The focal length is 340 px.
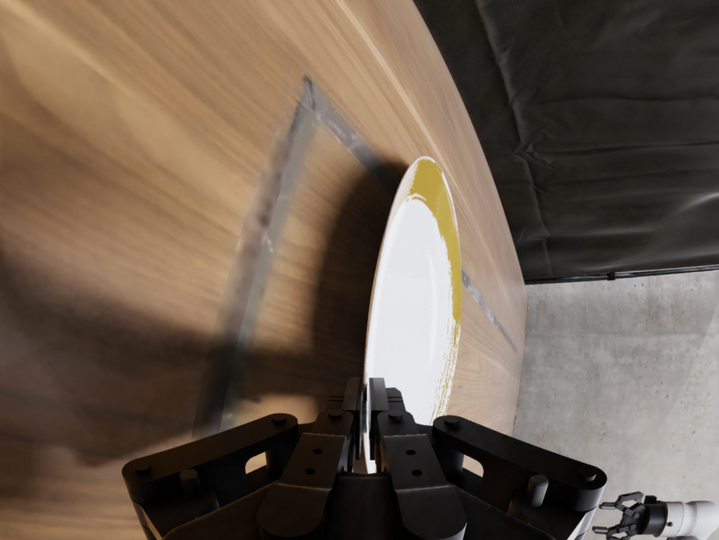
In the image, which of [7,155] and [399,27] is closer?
[7,155]

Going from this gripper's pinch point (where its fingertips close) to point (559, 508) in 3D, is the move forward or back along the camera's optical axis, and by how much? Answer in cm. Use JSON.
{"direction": "back", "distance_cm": 8.4}

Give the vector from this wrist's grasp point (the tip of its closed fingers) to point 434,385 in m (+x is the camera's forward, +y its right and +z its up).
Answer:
(0.177, 0.071, -0.055)

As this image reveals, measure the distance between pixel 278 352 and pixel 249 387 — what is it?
2.3cm

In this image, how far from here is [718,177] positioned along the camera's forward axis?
0.391 metres

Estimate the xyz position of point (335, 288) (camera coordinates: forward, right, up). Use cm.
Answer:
(19.6, -1.4, -1.0)

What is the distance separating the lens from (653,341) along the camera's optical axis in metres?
0.920

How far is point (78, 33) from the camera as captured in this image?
0.226ft

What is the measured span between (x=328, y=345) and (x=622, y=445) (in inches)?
50.97

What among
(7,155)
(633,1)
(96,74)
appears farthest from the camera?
(633,1)

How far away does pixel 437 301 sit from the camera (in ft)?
1.087

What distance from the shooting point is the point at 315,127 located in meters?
0.180

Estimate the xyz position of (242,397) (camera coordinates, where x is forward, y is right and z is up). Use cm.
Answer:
(13.7, -5.1, -5.6)

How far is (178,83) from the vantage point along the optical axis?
10.8cm

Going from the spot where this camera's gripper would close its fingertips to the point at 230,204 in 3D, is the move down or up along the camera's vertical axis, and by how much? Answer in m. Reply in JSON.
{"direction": "up", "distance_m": 0.086}

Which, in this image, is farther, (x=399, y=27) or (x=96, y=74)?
(x=399, y=27)

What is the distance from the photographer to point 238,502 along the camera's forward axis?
0.063 metres

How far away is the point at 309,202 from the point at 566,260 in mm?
1053

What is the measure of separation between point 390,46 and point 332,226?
0.192m

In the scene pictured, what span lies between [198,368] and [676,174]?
2.534 ft

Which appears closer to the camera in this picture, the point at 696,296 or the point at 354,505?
the point at 354,505

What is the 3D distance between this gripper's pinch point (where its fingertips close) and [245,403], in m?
0.054

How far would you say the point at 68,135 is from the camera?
0.075 meters

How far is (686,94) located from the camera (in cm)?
28.9

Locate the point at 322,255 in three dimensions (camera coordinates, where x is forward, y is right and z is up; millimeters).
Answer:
(186, -20, 8)

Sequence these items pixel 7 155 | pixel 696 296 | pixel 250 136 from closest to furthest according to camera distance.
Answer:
pixel 7 155 < pixel 250 136 < pixel 696 296

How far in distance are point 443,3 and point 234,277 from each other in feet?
1.303
